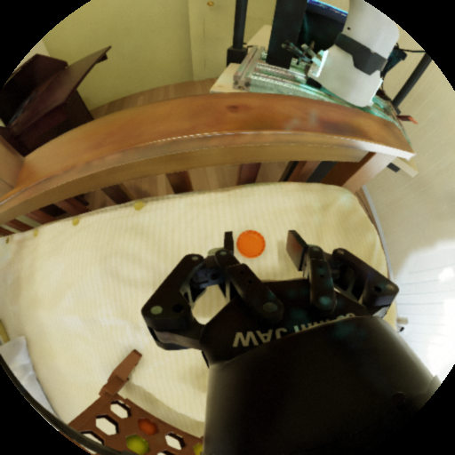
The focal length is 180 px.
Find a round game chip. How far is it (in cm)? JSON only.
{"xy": [251, 248], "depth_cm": 19.6}
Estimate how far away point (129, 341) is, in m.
0.176
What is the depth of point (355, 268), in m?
0.096
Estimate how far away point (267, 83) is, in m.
0.294
